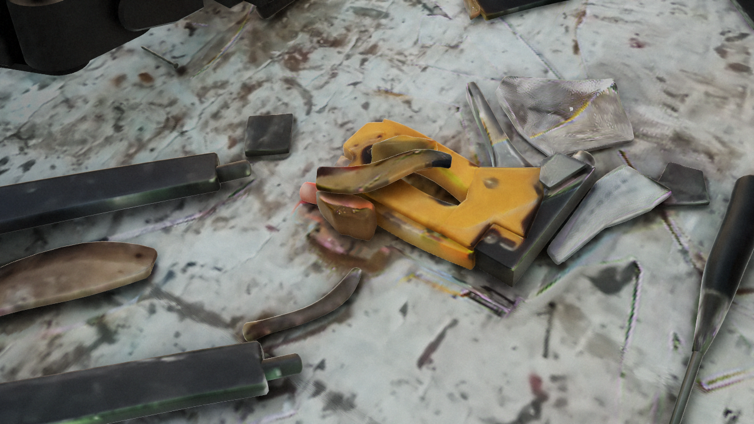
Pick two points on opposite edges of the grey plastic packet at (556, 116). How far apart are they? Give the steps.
True size ≈ 9.5 cm
Endpoints: (507, 115), (628, 118)
Size in pixels = √((628 − 507)² + (118 − 115)²) = 121 px
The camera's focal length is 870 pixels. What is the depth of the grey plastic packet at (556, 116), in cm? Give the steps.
Distance from the camera = focal length × true size / size in pixels = 870 × 9.5 / 121 = 68.3 cm
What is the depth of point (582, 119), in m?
0.696
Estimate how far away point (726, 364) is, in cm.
56.8
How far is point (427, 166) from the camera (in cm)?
63.0
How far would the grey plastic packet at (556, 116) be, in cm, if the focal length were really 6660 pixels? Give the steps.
Distance from the camera = focal length × true size / size in pixels = 6660 × 9.5 / 121 = 522.9 cm
